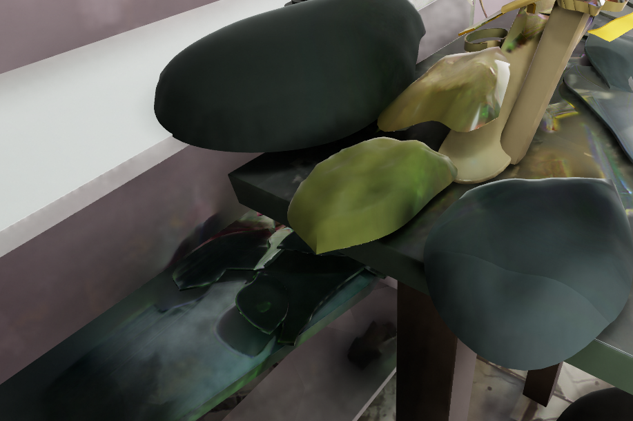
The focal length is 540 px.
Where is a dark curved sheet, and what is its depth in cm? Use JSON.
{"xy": [542, 273], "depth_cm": 27.3}
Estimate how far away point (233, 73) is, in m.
0.413
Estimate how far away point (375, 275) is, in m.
0.763
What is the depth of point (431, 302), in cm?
37.6
